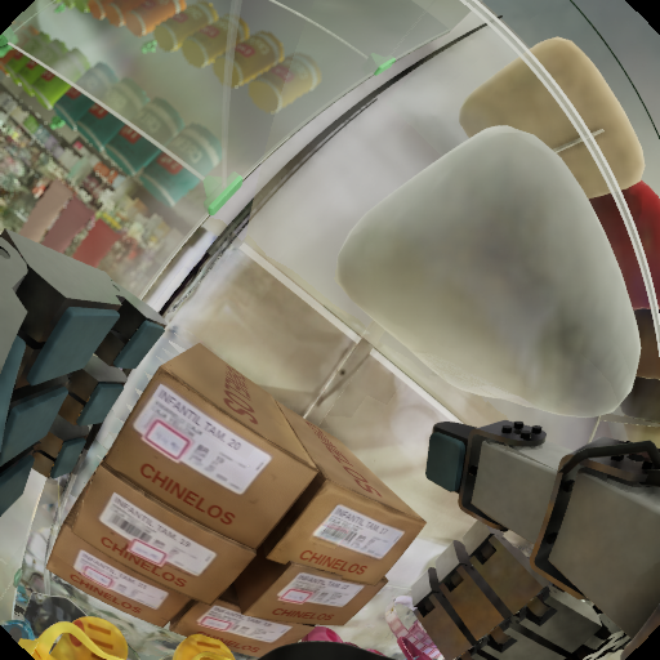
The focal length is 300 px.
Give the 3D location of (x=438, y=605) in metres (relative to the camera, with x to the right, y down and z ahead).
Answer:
(0.080, 0.203, 0.149)

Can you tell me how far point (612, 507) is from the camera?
0.040 m

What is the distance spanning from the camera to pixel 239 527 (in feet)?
0.435

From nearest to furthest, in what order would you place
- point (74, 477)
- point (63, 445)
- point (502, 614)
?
point (63, 445) → point (502, 614) → point (74, 477)

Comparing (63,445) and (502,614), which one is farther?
(502,614)

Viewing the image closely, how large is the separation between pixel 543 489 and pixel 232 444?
12.8 centimetres

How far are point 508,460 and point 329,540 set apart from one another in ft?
0.415

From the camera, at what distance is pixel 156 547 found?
117 mm

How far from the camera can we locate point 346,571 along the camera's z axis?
159 mm

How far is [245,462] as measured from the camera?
5.30 inches

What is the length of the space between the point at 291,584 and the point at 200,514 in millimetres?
80

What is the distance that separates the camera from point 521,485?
2.88 inches

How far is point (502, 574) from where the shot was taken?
0.428ft

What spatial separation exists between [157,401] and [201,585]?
118mm

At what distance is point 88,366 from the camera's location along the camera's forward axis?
0.306 feet

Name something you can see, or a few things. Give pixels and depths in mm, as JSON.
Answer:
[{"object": "brown box", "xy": [236, 489], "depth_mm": 133}]

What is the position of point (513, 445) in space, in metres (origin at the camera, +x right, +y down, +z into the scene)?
(0.059, 0.037, 0.081)

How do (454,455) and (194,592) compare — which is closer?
(454,455)
